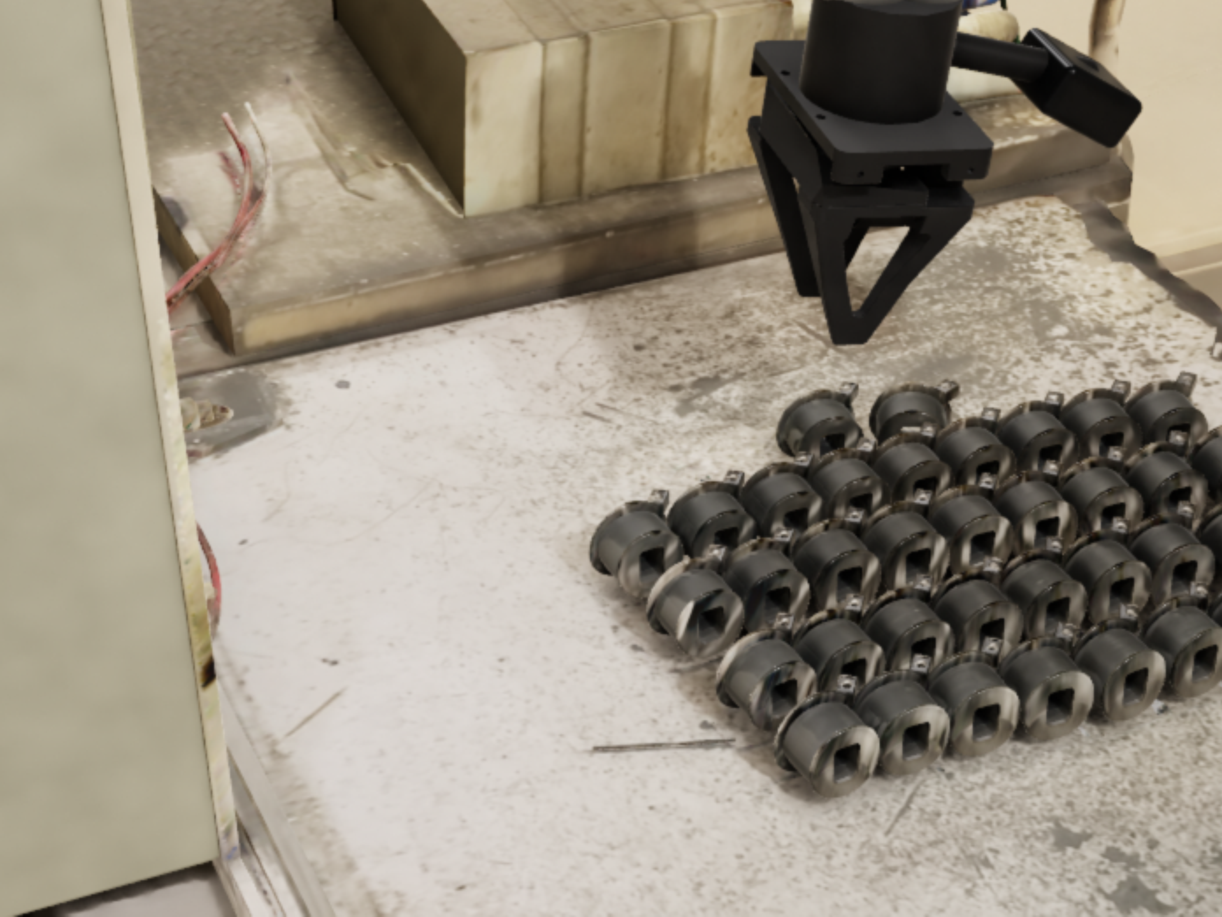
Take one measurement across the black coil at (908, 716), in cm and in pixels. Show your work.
True size ≈ 3.7 cm
Edges: (886, 673), (933, 762)
Apparent size = √((933 − 886)² + (762 − 673)²) = 101 px
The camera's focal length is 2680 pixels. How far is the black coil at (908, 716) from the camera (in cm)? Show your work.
Depth = focal length × true size / apparent size = 2680 × 3.7 / 101 = 98.2 cm
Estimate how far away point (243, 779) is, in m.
0.952
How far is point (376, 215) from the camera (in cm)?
129.2
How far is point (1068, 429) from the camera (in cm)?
112.6
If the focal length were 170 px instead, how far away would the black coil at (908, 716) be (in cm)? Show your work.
Depth = focal length × true size / apparent size = 170 × 3.7 / 101 = 6.2 cm
